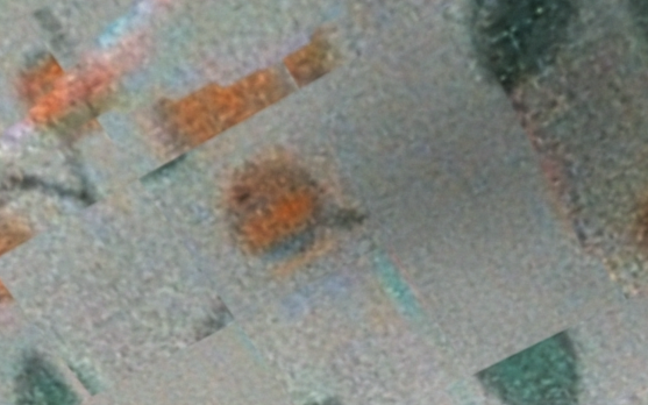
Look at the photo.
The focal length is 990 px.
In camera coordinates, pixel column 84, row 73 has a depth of 0.203 m.
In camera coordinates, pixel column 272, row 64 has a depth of 0.203 m.
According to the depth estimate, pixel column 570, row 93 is 0.206 m from the camera.
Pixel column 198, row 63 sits 0.203 m from the camera.
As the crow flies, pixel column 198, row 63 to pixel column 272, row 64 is 0.015 m.
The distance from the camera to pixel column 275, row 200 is 0.214 m.
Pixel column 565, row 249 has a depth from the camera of 0.220 m.
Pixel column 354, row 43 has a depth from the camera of 0.202 m.
